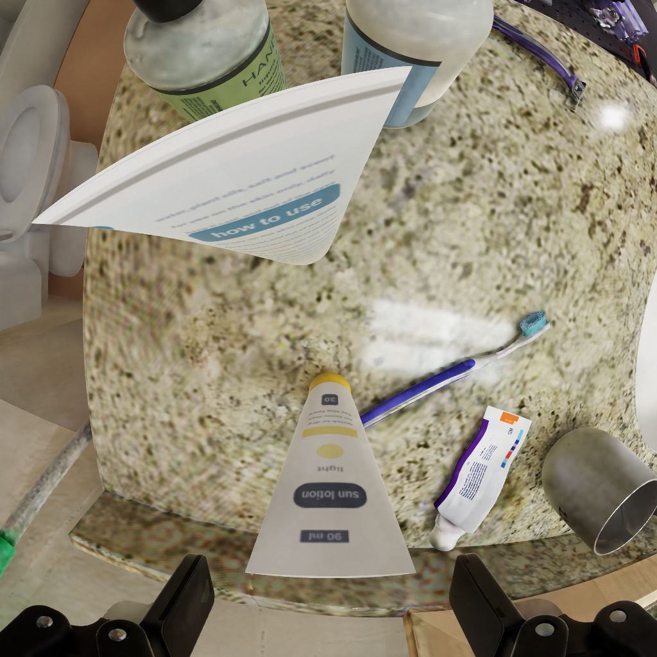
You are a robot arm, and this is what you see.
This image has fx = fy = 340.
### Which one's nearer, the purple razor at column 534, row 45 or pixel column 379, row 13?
pixel column 379, row 13

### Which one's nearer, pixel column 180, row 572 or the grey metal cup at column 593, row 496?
pixel column 180, row 572

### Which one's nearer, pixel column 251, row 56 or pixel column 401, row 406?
pixel column 251, row 56

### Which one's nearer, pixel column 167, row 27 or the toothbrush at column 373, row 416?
pixel column 167, row 27

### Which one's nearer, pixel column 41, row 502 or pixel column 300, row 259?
pixel column 300, row 259

